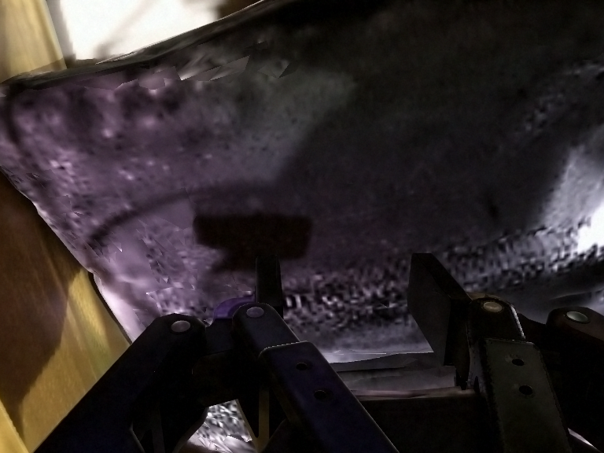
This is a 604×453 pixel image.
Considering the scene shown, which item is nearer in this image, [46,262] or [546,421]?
[546,421]

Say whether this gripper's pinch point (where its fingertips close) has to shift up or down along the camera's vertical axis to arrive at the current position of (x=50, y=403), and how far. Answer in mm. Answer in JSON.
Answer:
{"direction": "down", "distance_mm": 57}

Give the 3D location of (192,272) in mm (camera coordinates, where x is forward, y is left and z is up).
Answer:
(221, 52, -22)

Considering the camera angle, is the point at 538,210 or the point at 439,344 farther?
the point at 538,210

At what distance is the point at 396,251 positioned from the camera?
8.73 inches

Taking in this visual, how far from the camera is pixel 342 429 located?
3.12 inches

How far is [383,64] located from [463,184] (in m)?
0.06

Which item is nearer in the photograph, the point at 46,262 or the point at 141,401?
the point at 141,401

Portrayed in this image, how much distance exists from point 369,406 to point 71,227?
0.16 m

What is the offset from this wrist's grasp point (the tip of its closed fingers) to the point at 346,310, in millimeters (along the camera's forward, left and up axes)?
(63, -7, -25)

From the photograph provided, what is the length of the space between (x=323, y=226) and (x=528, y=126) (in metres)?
0.09

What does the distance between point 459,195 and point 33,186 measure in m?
0.18

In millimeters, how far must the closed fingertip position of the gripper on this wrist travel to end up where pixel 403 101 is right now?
74

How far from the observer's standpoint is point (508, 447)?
7.8 cm

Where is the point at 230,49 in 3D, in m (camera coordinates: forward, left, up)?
(0.178, 0.027, 0.067)

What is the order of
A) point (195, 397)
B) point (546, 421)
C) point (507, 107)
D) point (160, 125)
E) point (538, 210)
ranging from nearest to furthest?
point (546, 421)
point (195, 397)
point (160, 125)
point (507, 107)
point (538, 210)

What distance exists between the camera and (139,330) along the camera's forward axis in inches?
9.90

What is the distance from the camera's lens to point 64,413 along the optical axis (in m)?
0.20

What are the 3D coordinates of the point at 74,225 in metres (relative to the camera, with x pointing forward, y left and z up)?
(0.198, 0.097, 0.000)

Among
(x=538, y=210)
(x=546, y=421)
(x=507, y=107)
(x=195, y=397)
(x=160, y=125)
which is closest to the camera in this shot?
(x=546, y=421)

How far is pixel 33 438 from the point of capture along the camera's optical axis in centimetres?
17.6

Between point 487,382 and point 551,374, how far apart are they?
0.132ft

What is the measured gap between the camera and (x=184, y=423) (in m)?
0.12

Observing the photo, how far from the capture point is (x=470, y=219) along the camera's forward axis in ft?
0.71

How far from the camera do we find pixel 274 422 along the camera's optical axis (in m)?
0.10

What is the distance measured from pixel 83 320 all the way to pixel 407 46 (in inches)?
7.65

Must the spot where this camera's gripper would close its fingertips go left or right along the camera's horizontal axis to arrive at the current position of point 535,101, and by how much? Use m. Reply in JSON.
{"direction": "right", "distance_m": 0.080}
